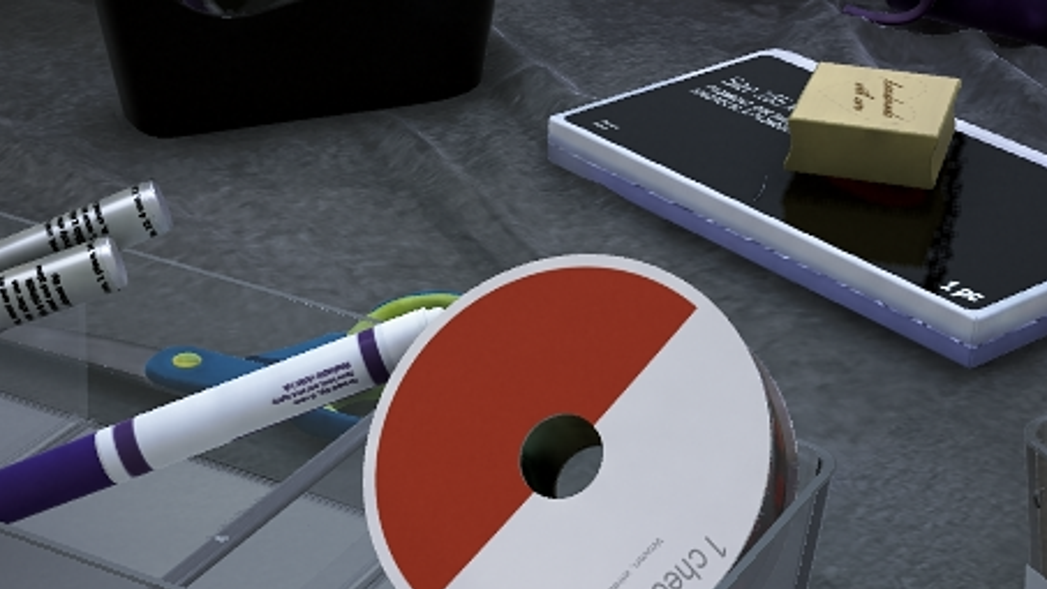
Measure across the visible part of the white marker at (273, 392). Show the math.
Real size ~ 1.4 cm
Edge pixels: (264, 367), (284, 420)
Size in pixels = sqrt((284 - 264)**2 + (420 - 367)**2) = 57 px
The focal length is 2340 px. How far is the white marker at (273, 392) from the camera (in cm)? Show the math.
Depth = focal length * real size / size in pixels = 2340 * 1.4 / 57 = 57.5 cm
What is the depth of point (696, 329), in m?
0.53
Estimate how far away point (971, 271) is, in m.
0.71
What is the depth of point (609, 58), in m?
0.91
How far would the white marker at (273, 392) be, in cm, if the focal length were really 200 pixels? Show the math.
Depth = focal length * real size / size in pixels = 200 * 1.4 / 57 = 4.9 cm
